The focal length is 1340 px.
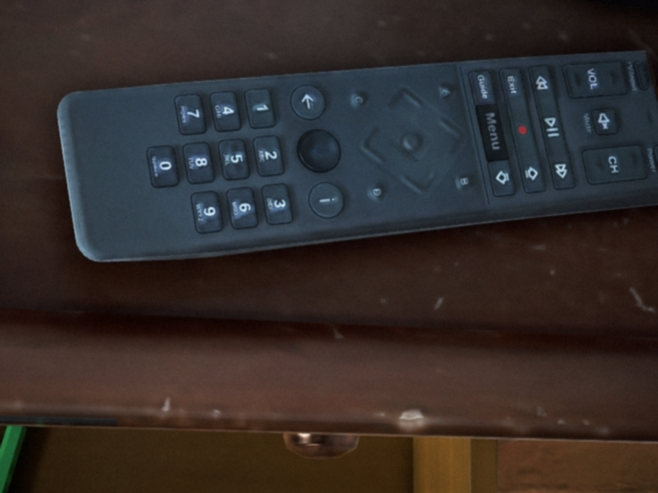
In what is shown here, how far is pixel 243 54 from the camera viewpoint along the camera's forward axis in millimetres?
383

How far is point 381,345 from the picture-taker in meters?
0.356

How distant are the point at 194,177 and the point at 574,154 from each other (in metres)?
0.109

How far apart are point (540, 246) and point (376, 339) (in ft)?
0.212

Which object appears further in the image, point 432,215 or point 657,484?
point 657,484

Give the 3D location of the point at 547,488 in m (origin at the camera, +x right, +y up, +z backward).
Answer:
(0.174, -0.193, -1.068)

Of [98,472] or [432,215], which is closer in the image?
[432,215]

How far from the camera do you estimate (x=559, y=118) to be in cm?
37.9

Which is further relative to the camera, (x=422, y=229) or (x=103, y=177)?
(x=422, y=229)

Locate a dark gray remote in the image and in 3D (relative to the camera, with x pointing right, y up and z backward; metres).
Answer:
[330, 141], at (0.000, 0.028, -0.358)

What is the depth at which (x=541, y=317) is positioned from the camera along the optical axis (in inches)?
15.22

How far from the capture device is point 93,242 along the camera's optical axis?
33.4cm

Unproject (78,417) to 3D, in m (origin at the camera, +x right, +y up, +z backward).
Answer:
(-0.060, -0.041, -0.323)

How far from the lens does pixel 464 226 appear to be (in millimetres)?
387

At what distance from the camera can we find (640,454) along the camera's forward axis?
42.98 inches

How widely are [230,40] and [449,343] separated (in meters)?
0.107

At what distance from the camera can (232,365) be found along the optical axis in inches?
13.42

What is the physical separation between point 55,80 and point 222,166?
58 millimetres
